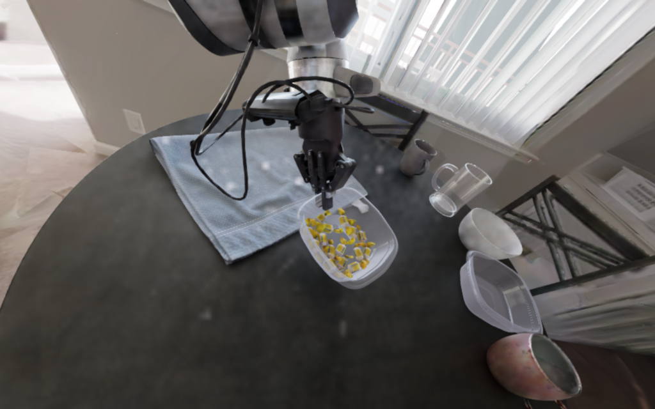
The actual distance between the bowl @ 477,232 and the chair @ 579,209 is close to 35.2 inches.
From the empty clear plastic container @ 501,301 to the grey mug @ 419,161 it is 17.7 inches.
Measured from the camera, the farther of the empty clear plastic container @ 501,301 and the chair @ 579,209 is the chair.
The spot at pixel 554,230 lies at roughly 41.5 inches from the camera.
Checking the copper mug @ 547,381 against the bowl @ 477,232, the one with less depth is the copper mug.
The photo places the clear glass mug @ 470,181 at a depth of 23.9 inches.
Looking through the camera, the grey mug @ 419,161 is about 28.4 inches away.
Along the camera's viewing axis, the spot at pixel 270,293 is 14.0 inches out.
